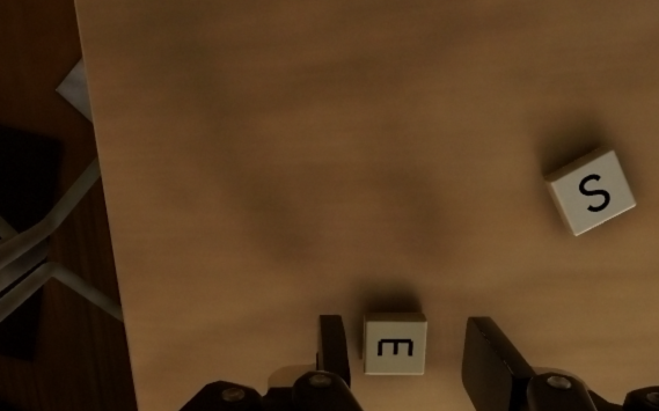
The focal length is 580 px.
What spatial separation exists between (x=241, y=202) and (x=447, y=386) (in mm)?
90

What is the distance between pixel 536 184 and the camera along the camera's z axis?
0.571 ft

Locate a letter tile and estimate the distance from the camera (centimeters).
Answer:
(398, 351), 17.7 centimeters

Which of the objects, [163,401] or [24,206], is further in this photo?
[24,206]

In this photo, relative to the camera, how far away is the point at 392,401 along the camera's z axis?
188mm

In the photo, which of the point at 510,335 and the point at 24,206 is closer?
the point at 510,335

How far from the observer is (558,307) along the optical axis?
182 millimetres

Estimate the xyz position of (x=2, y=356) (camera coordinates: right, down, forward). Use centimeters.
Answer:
(-57.5, 26.5, 97.3)

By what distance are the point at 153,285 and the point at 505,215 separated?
0.360 feet

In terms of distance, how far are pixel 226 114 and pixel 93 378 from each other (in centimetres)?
96.8

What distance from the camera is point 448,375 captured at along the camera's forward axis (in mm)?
187

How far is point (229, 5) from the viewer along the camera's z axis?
0.161m

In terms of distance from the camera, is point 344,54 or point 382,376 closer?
point 344,54

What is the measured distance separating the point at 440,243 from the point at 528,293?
0.107 ft

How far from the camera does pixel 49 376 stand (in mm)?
984

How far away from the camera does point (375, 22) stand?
163mm

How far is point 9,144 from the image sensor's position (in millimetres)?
893

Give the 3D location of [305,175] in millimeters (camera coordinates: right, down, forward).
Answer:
(-7, -8, 171)
